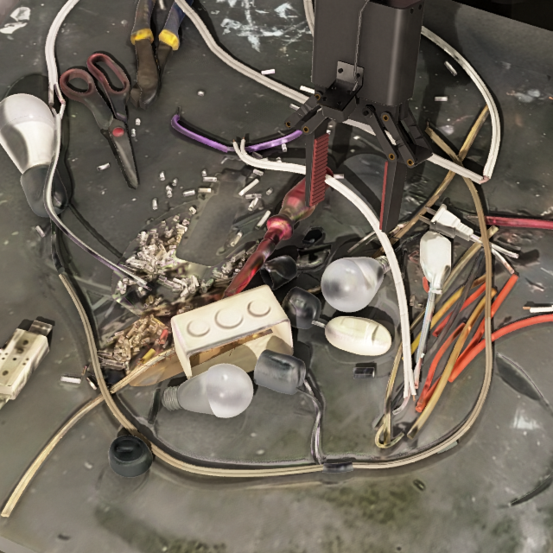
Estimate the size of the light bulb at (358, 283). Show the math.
Actual span ≈ 6.0 cm
Edges: (321, 285), (381, 283)
Span in pixels = √((381 - 321)² + (285 - 283)²) = 60 px
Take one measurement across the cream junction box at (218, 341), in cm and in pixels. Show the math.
Actual span ≈ 10.9 cm
Edges: (178, 355), (287, 317)
Span in pixels = √((287 - 178)² + (355 - 317)²) = 115 px
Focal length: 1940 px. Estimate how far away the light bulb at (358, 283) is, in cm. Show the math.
Depth = focal length · actual span / span in pixels = 1940 · 6.0 / 60 = 194.0 cm
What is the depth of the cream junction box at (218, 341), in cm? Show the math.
Depth = focal length · actual span / span in pixels = 1940 · 10.9 / 115 = 183.9 cm
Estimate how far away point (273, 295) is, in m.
1.83
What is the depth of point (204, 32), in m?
2.10
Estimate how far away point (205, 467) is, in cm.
176.5
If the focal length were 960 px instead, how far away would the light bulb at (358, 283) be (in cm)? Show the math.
Depth = focal length · actual span / span in pixels = 960 · 6.0 / 60 = 96.0 cm
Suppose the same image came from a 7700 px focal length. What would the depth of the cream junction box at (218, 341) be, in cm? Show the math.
Depth = focal length · actual span / span in pixels = 7700 · 10.9 / 115 = 729.8 cm
